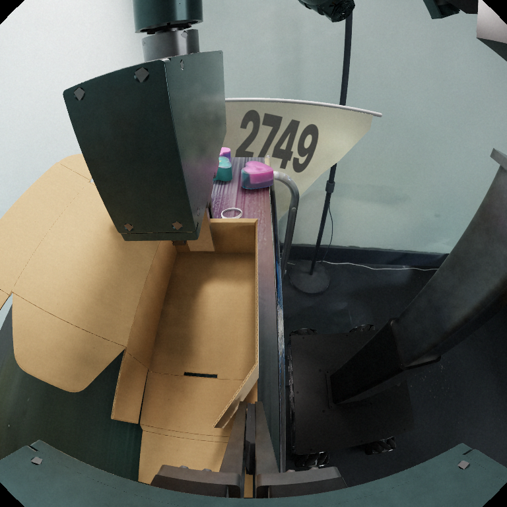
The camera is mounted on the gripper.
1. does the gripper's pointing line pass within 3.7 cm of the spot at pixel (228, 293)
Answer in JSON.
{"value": false}
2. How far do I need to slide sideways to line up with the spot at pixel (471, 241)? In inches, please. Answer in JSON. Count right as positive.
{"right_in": 13.5}
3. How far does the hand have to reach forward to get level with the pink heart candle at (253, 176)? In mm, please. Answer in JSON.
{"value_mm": 158}
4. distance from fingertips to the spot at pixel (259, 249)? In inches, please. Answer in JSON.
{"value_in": 6.4}
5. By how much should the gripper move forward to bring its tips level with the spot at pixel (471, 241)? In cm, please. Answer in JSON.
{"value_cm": 11.9}
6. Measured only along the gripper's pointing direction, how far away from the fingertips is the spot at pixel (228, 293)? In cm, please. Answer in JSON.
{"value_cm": 7.4}
